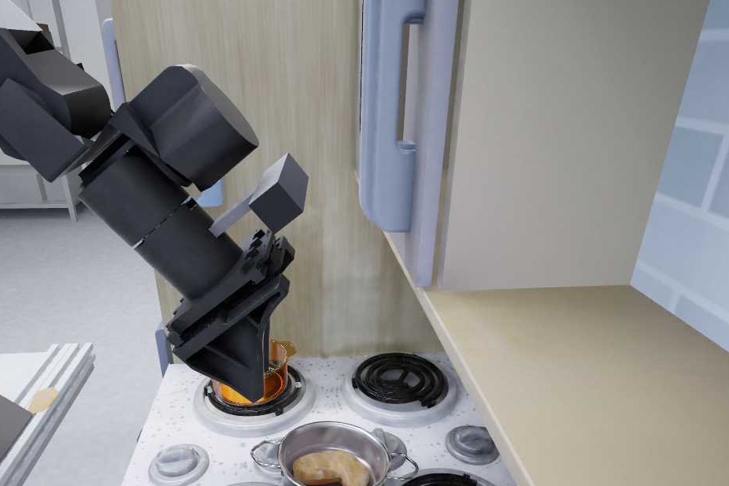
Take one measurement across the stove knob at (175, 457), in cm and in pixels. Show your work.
Actual size ≈ 2.8 cm
Opposite edges: (173, 445), (178, 476)
Size in pixels = √((178 − 173)² + (476 − 445)²) = 31 px
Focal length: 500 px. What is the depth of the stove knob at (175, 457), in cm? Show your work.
Depth = focal length × actual size ÷ size in pixels = 500 × 2.8 ÷ 31 = 45.2 cm
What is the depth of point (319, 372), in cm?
62.1
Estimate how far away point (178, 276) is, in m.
0.362
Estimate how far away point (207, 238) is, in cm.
36.2
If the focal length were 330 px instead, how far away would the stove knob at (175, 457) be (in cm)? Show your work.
Depth = focal length × actual size ÷ size in pixels = 330 × 2.8 ÷ 31 = 29.8 cm
